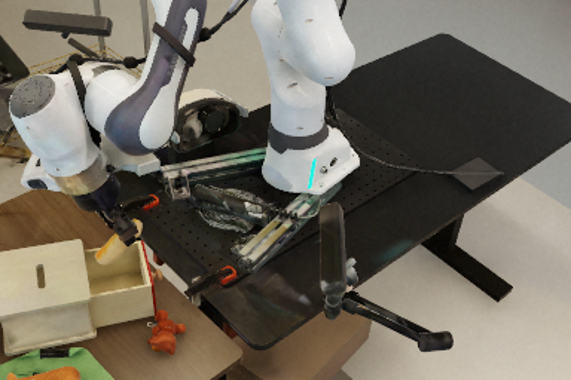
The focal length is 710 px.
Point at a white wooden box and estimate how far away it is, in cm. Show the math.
Location: (63, 284)
Opposite edges: (67, 240), (84, 339)
Span in the image = √((84 − 67)² + (339 − 240)²) = 100 px
Real span ≈ 18.2 cm
Depth = focal length × real span / span in the image = 710 × 18.2 / 100 = 129.2 cm
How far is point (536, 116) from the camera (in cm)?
197.2
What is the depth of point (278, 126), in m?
1.452
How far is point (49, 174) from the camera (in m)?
1.055
